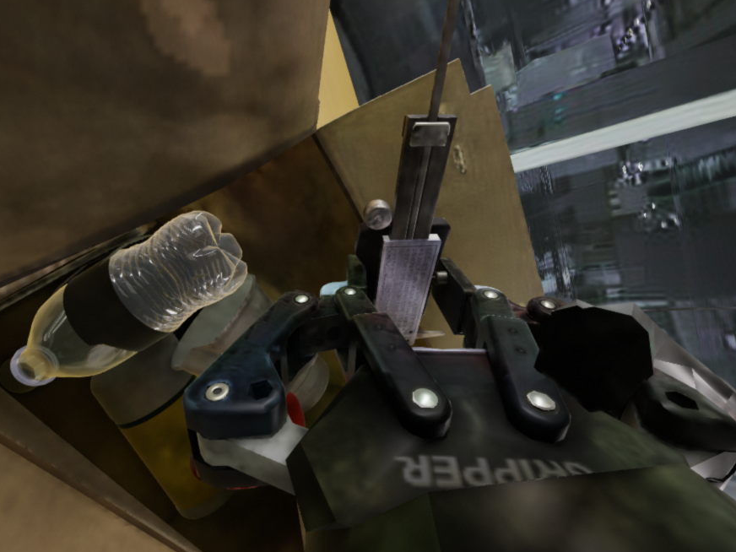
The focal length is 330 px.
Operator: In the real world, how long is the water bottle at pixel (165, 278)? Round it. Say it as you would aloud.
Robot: Seventeen centimetres
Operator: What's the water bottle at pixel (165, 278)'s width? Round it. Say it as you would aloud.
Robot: Six centimetres
